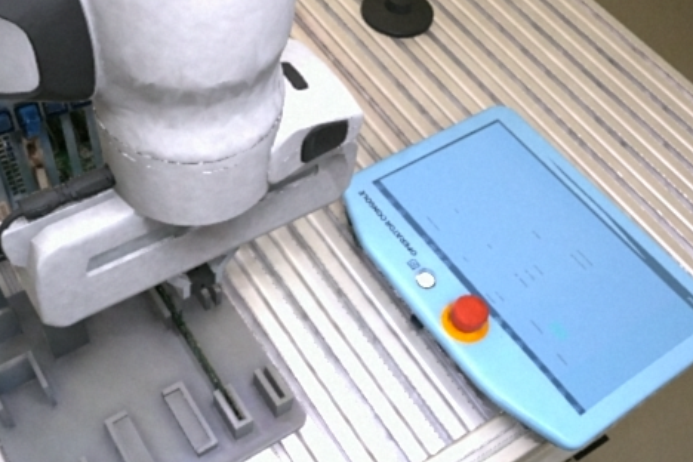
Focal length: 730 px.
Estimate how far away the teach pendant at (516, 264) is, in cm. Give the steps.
Actual size ≈ 29.6 cm
Edges: (400, 151), (650, 395)
Size in pixels = sqrt((650 - 400)^2 + (395 - 151)^2) = 349 px
Depth = focal length * actual size / size in pixels = 730 * 29.6 / 349 = 61.9 cm
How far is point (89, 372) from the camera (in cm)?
57.2
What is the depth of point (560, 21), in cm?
85.0
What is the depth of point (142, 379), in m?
0.573
